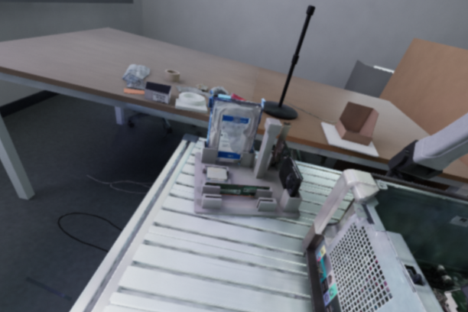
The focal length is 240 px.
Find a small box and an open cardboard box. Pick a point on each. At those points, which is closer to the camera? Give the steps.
Small box: at (162, 91), depth ~ 97.3 cm
Open cardboard box: at (350, 126), depth ~ 118.3 cm
Compare the depths: 97.3 < 118.3
Closer: small box
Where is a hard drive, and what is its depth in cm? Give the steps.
Position in the image: (239, 123)
Edges: (226, 162), (236, 99)
Size in pixels = sqrt((236 - 226)**2 + (162 - 99)**2) = 64 px
True size ~ 14.7 cm
Distance from the camera = focal length * true size / size in pixels = 240 * 14.7 / 64 = 55.1 cm
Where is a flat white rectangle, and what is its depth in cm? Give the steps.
Position in the image: (332, 132)
Edges: (323, 131), (379, 155)
Size in pixels = sqrt((379 - 323)**2 + (155 - 131)**2) = 61 px
True size ~ 26.0 cm
Distance from the camera = focal length * true size / size in pixels = 240 * 26.0 / 61 = 102.3 cm
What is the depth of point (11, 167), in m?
1.244
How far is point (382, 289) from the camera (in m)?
0.235
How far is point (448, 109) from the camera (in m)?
1.464
